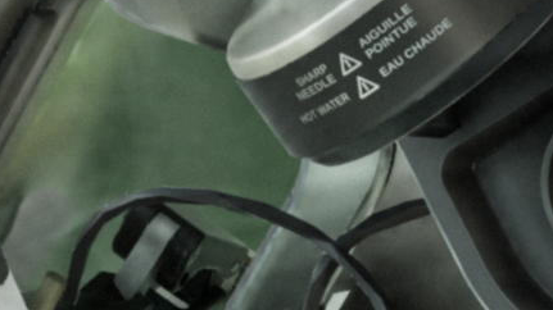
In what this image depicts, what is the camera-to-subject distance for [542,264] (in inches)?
54.34

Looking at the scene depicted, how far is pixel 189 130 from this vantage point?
1.646 m

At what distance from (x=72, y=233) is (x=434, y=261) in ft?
0.417

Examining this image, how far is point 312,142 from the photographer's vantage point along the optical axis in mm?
1284

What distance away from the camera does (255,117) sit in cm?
167.3

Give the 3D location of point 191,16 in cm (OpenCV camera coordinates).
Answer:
(-2.4, -3.9, 132.7)

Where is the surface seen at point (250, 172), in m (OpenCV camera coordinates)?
(-0.009, 0.006, 1.695)

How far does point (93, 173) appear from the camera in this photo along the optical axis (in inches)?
63.59

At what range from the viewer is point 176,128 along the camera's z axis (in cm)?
163.9

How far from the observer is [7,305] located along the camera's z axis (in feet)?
4.855

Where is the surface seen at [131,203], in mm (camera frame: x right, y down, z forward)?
(-46, 15, 1476)

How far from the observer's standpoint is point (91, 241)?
1488 millimetres

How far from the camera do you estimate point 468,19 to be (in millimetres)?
1256
